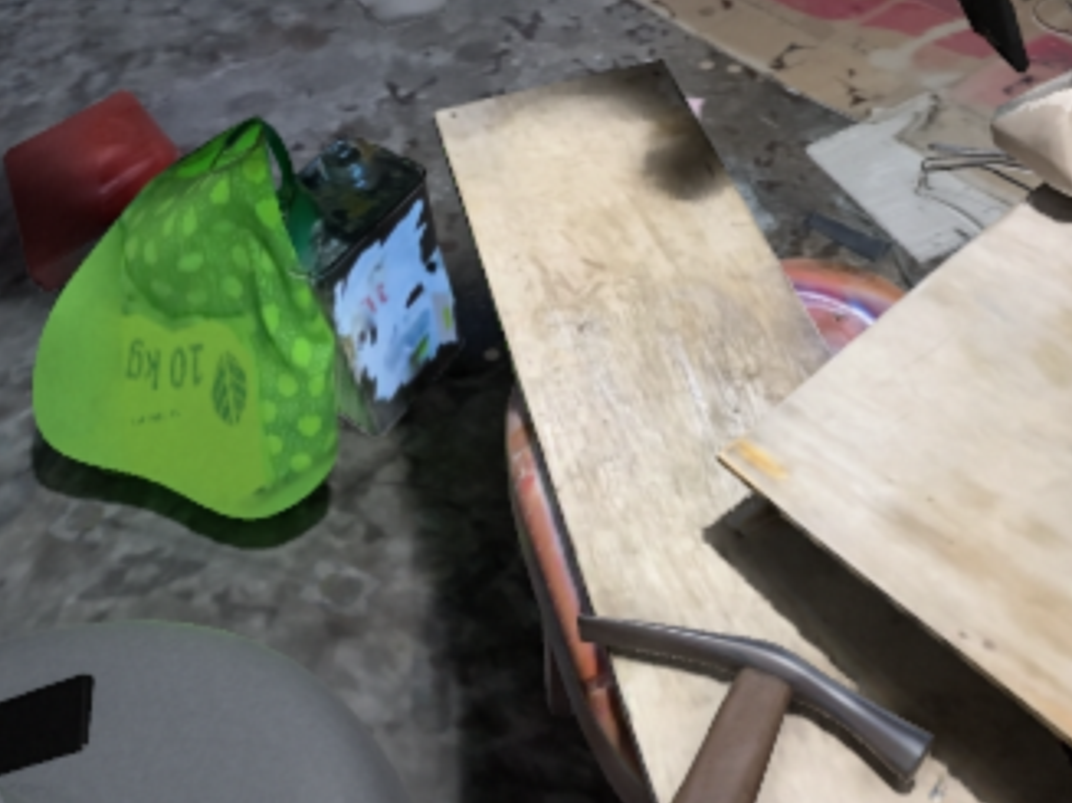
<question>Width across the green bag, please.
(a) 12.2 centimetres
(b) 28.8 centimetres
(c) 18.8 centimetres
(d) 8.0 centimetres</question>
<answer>(b) 28.8 centimetres</answer>
